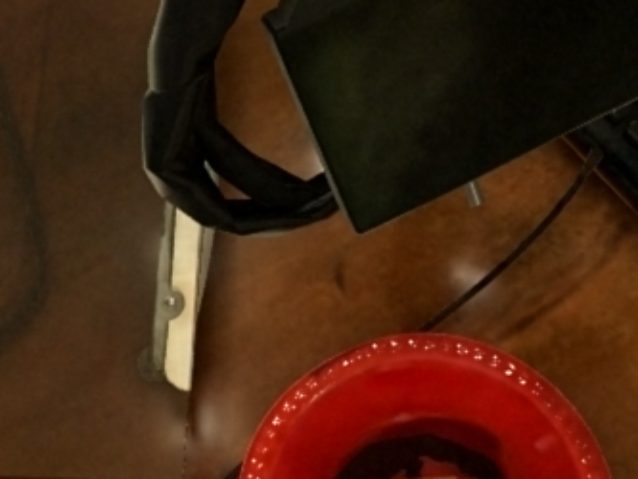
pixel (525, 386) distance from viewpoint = 38.3 cm
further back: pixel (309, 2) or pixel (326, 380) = Pixel (326, 380)
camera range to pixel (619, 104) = 16.3 cm
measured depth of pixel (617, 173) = 43.7 cm
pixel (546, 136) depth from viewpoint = 16.2 cm
